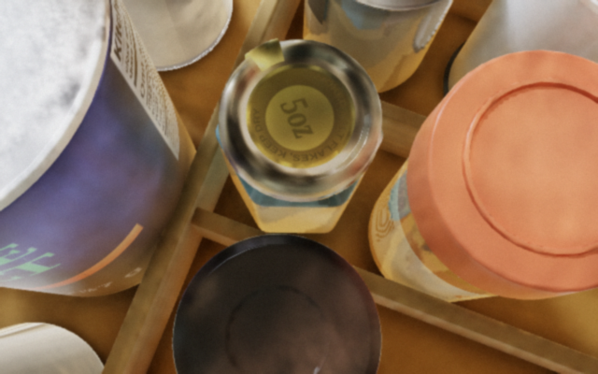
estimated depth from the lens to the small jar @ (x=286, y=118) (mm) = 175
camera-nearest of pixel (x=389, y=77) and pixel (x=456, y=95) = pixel (x=456, y=95)
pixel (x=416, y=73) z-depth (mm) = 260
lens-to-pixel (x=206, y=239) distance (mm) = 242
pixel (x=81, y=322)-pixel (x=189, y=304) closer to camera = pixel (x=189, y=304)
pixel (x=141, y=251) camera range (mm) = 197
